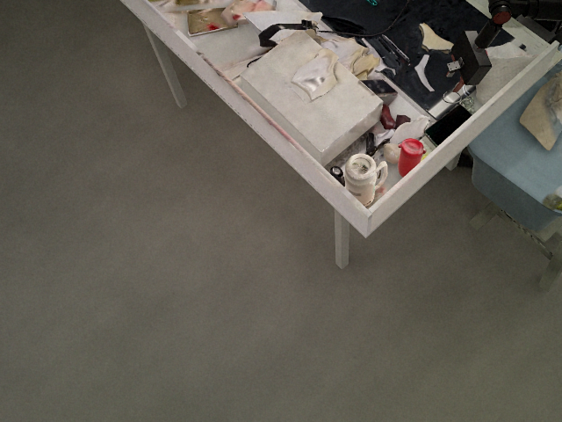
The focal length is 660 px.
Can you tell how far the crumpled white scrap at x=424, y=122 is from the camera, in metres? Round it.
2.1

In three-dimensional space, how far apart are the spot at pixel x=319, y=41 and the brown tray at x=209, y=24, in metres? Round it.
0.4

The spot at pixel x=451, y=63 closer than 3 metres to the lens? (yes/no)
Yes

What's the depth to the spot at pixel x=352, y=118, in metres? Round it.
2.0

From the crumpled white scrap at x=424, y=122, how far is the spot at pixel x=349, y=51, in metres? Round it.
0.4

